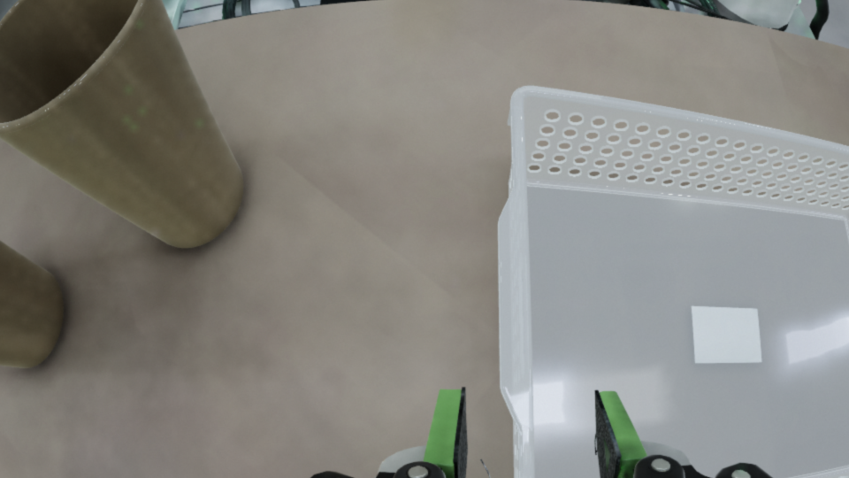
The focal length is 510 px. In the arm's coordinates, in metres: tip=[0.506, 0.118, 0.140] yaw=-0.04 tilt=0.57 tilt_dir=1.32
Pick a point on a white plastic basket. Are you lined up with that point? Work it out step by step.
White plastic basket: pixel (610, 266)
Spot straight below the gripper: (489, 419)
Error right in the image ≈ 0.070 m
Error up in the image ≈ 0.086 m
Image right, in the arm's axes = (cos(yaw), sin(yaw)) = (cos(-0.04), sin(-0.04)) = (0.999, -0.040)
Image up, in the arm's axes = (-sin(yaw), cos(yaw)) = (0.040, 0.999)
Move = error right * image right + error up * image up = 0.070 * (0.999, -0.040) + 0.086 * (0.040, 0.999) = (0.073, 0.083) m
New position = tip + move = (0.506, 0.118) + (0.073, 0.083) = (0.579, 0.201) m
Distance to move = sqrt(0.073^2 + 0.083^2) = 0.111 m
Lined up (within 0.02 m)? 0.111 >= 0.02, so no
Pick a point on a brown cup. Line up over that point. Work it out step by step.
Brown cup: pixel (80, 60)
Spot straight below the gripper: (489, 419)
Error right in the image ≈ -0.209 m
Error up in the image ≈ 0.146 m
Image right, in the arm's axes = (cos(yaw), sin(yaw)) = (cos(-0.04), sin(-0.04)) = (0.999, -0.040)
Image up, in the arm's axes = (-sin(yaw), cos(yaw)) = (0.040, 0.999)
Move = error right * image right + error up * image up = -0.209 * (0.999, -0.040) + 0.146 * (0.040, 0.999) = (-0.203, 0.154) m
New position = tip + move = (0.506, 0.118) + (-0.203, 0.154) = (0.303, 0.272) m
Distance to move = sqrt((-0.203)^2 + 0.154^2) = 0.255 m
Lined up to begin with (within 0.02 m)? 0.255 >= 0.02, so no
